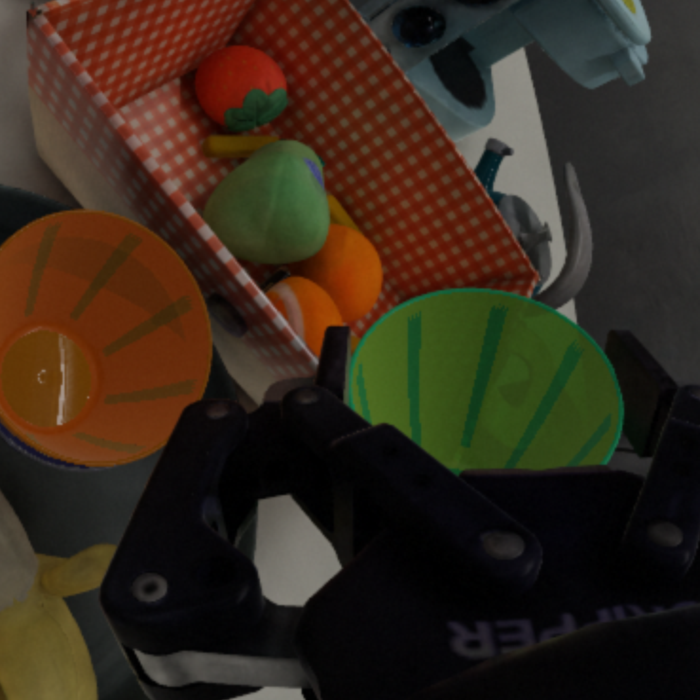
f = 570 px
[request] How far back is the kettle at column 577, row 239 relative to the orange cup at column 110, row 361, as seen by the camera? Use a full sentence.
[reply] Seen from the camera, the kettle at column 577, row 239 lies further off than the orange cup at column 110, row 361 by about 12.9 cm.
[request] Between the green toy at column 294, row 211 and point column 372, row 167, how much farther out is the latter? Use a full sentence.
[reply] The depth of point column 372, row 167 minus the depth of the green toy at column 294, row 211 comes out to 7.0 cm.
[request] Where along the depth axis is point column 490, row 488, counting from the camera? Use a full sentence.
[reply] The camera sees point column 490, row 488 at a depth of 9.6 cm.
